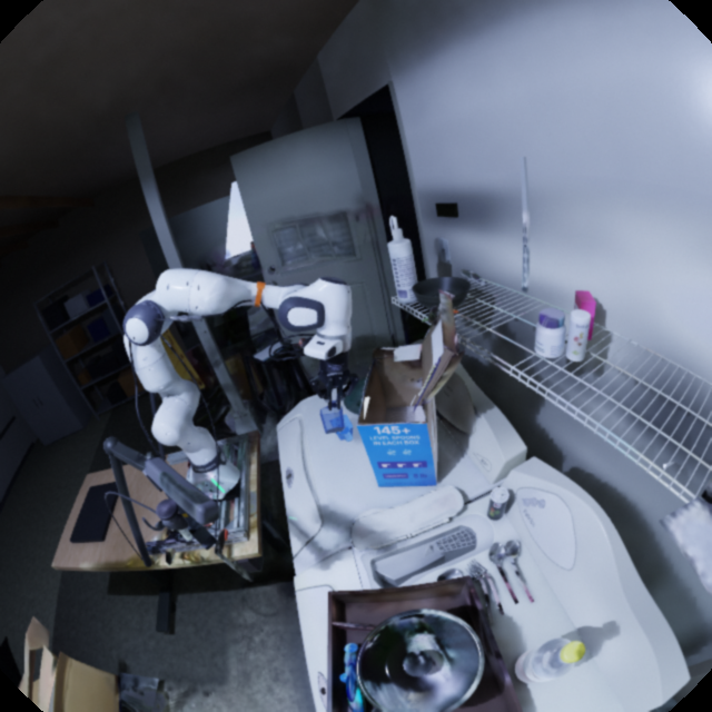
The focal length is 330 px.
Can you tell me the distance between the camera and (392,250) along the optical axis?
40.18 inches

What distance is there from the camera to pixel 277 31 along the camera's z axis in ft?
3.45

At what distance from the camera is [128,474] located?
1246mm

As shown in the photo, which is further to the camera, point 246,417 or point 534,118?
point 246,417

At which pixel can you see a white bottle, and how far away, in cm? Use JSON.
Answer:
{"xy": [401, 253], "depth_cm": 101.1}

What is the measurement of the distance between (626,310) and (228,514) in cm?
136.9

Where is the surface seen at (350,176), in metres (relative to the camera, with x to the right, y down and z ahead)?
(-0.033, -1.190, 1.941)

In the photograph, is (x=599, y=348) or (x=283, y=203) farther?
(x=283, y=203)

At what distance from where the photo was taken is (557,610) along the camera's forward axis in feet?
1.40

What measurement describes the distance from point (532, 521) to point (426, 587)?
274 mm

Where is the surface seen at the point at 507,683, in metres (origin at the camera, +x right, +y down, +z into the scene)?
(0.259, 0.558, 0.309)

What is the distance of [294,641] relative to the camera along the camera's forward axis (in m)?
1.15

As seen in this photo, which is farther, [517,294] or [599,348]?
[517,294]

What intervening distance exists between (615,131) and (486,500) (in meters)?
0.95

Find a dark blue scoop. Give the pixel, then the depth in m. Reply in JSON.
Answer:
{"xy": [336, 422], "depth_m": 0.910}

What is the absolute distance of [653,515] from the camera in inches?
25.38

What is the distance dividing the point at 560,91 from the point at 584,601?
1144mm

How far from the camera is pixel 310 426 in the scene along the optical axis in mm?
1129

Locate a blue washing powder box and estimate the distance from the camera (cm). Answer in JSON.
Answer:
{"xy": [399, 447], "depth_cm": 74.3}

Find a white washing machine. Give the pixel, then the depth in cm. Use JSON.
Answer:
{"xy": [293, 476], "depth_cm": 100.3}

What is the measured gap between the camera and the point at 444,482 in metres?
0.81
